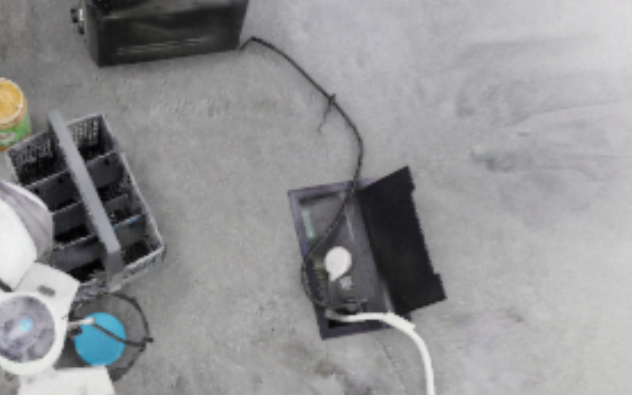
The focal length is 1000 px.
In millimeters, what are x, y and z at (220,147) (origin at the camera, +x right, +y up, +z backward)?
(-146, 77, -1523)

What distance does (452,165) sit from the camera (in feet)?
5.211

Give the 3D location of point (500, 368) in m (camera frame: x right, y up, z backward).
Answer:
(0.259, -0.244, -1.506)

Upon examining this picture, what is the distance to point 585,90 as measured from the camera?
167.2 centimetres

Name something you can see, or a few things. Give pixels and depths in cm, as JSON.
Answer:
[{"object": "grey cutlery basket", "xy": [103, 167], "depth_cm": 139.1}, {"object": "peanut butter jar", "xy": [12, 124], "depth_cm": 136.2}, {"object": "black power cable", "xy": [352, 302], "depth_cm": 148.8}]

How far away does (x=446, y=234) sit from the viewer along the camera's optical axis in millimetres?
1552

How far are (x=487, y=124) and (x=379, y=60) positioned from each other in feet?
0.632

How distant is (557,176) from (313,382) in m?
0.503

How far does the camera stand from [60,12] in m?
1.538

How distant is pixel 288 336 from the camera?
1458 millimetres

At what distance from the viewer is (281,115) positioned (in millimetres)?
1559

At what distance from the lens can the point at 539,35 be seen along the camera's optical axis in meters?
1.687

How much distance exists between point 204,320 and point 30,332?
1.504 ft

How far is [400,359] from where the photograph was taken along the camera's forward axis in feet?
4.857
